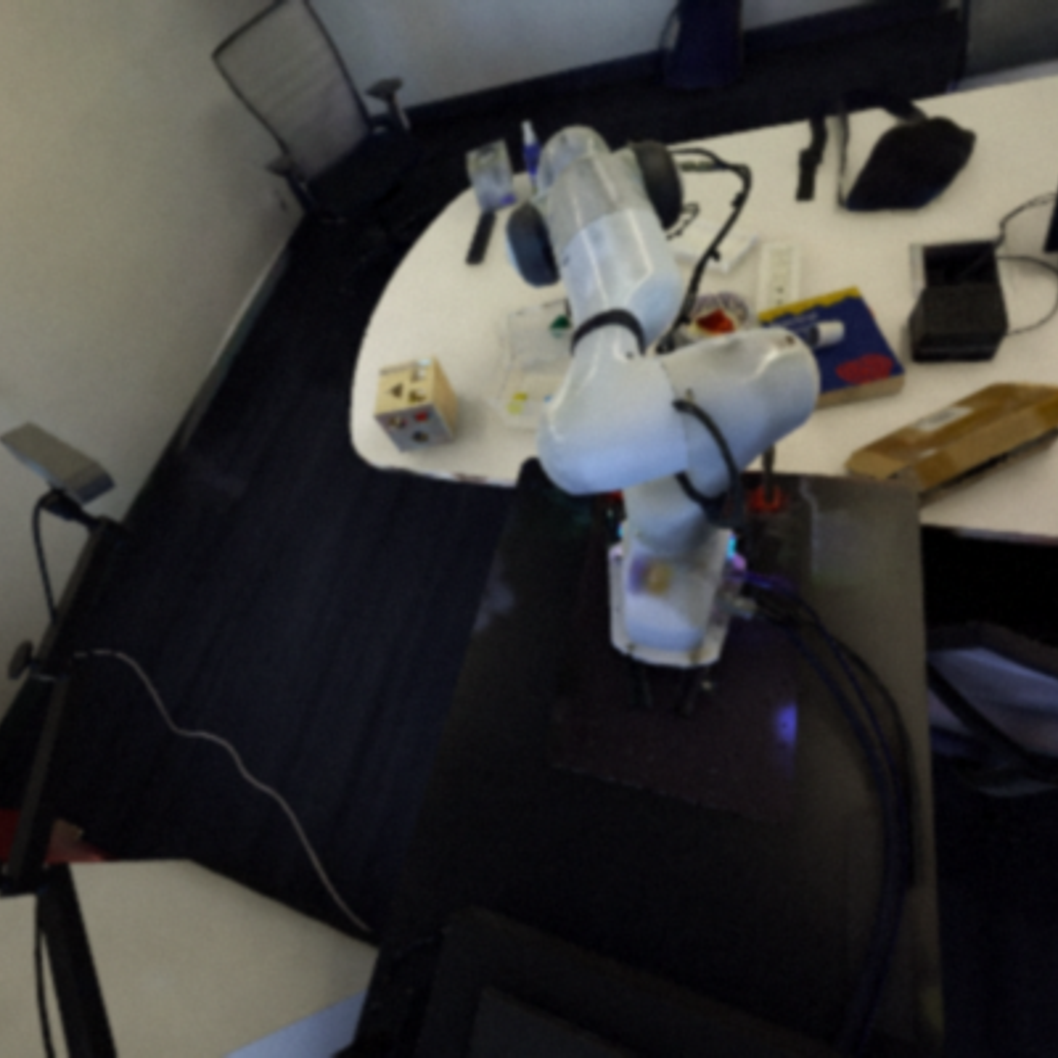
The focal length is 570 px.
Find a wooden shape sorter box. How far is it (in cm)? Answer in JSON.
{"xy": [445, 413], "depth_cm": 127.5}
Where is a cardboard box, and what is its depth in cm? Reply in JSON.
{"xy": [1024, 406], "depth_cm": 84.6}
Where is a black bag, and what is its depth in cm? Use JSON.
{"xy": [900, 162], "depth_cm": 121.9}
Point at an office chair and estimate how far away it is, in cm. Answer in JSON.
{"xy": [358, 162], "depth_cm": 255.9}
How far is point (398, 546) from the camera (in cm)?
216.3
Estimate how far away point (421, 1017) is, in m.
0.685
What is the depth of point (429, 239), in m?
1.733
